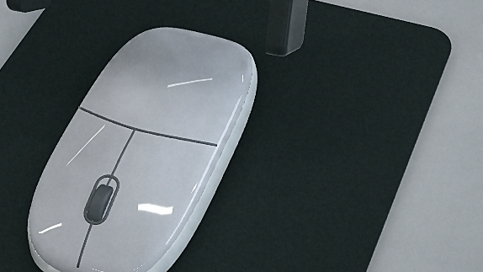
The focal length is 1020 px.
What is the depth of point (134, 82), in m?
0.372
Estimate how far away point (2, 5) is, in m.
0.444
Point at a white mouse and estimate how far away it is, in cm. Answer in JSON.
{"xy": [151, 133], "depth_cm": 35.4}
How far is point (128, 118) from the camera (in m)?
0.360
